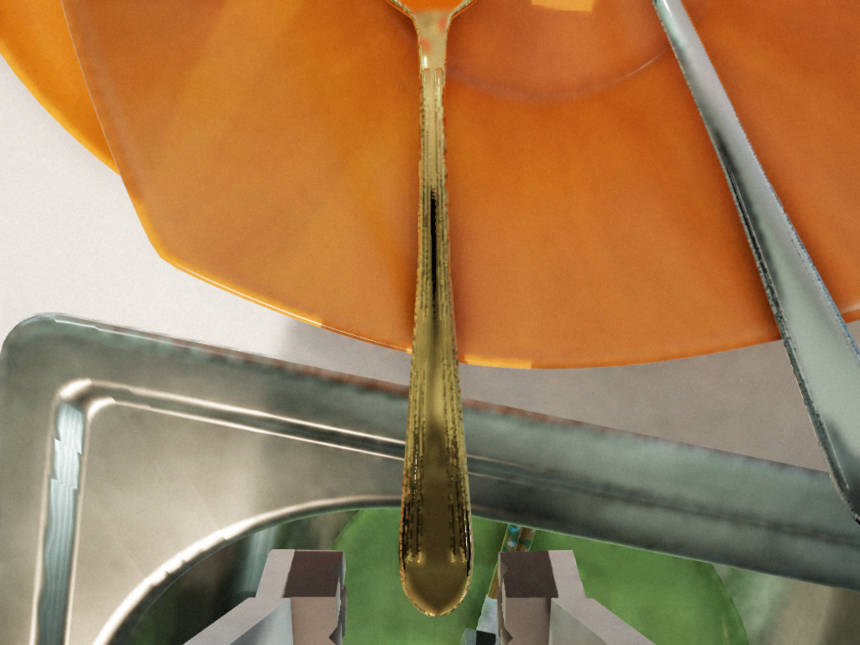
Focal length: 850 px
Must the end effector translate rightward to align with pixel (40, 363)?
Nope
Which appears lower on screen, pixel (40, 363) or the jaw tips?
The jaw tips
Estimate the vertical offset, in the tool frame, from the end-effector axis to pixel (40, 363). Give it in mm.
13 mm up
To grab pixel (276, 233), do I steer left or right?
Left
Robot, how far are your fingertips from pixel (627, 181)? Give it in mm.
100 mm
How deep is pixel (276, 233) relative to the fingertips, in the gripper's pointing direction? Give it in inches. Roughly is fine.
1 in
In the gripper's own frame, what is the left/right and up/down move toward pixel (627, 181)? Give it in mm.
48 mm right and 71 mm up
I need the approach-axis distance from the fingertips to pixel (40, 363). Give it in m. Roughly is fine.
0.08 m
